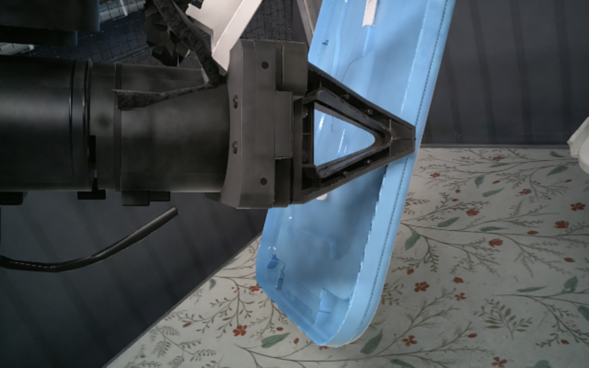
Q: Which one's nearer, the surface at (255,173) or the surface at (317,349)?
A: The surface at (255,173)
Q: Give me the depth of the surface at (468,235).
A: Around 0.613 meters
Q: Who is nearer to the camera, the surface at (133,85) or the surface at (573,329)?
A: The surface at (133,85)
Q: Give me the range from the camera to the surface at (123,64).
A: Around 0.219 meters
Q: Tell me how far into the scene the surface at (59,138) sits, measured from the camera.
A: Around 0.197 meters
